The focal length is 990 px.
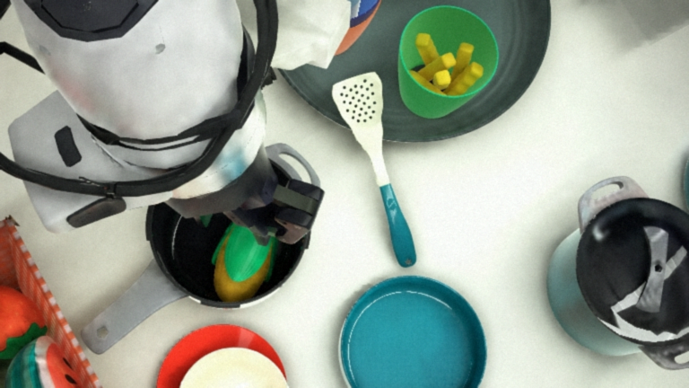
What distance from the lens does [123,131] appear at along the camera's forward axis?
429mm

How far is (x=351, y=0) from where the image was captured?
758mm

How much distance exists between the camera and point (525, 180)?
832 millimetres

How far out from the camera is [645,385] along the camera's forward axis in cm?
79.5

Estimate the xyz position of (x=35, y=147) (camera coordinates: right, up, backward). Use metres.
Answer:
(-0.157, 0.023, -0.502)

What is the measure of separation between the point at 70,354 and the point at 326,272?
21.2 cm

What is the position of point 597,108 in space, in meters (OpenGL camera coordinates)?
(0.220, 0.074, -0.858)

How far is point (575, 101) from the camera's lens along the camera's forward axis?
0.858 meters

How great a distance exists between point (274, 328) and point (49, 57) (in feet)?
1.391

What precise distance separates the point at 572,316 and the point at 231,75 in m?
0.423

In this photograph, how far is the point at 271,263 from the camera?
0.751 metres

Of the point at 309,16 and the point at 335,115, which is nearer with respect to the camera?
the point at 309,16

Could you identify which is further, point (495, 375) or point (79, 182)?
point (495, 375)

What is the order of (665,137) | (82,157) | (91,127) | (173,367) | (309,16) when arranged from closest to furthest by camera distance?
(91,127), (82,157), (309,16), (173,367), (665,137)

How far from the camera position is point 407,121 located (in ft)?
2.705

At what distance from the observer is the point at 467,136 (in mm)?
837

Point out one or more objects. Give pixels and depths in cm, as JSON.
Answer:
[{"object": "teal pot", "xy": [584, 329], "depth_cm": 75.7}, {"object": "spatula", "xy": [396, 217], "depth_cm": 78.6}, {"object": "toy fry", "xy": [441, 64], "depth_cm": 78.6}]

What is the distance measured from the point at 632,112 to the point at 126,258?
447mm
